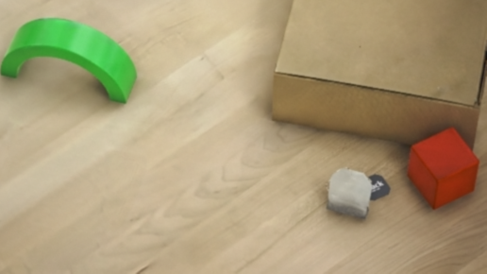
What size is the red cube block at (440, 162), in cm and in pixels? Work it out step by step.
True span ≈ 7.1 cm
Endpoints: (428, 137), (458, 198)
Span in the image = √((458 - 428)² + (198 - 137)²) = 68 px
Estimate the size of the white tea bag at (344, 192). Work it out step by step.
True span ≈ 4.3 cm
Endpoints: (328, 189), (369, 197)
Span in the image = √((369 - 328)² + (197 - 189)²) = 42 px
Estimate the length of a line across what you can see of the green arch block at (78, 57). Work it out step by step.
True span ≈ 13.7 cm
Endpoints: (11, 42), (135, 70)
Span in the image = √((135 - 11)² + (70 - 42)²) = 127 px
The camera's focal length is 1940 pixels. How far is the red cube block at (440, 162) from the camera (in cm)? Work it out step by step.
Distance = focal length · true span / span in the image = 1940 · 7.1 / 68 = 202.6 cm
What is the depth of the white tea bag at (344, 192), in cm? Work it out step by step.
Distance = focal length · true span / span in the image = 1940 · 4.3 / 42 = 198.6 cm
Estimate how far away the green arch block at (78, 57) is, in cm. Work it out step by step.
Distance = focal length · true span / span in the image = 1940 · 13.7 / 127 = 209.3 cm
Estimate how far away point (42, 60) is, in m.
2.117
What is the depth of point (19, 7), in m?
2.167
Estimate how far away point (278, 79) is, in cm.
200.0
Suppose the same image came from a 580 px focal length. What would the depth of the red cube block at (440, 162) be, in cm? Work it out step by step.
Distance = focal length · true span / span in the image = 580 · 7.1 / 68 = 60.6 cm
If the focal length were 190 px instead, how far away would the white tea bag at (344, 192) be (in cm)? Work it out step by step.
Distance = focal length · true span / span in the image = 190 · 4.3 / 42 = 19.5 cm
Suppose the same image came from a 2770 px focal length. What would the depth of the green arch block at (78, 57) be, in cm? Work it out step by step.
Distance = focal length · true span / span in the image = 2770 · 13.7 / 127 = 298.8 cm
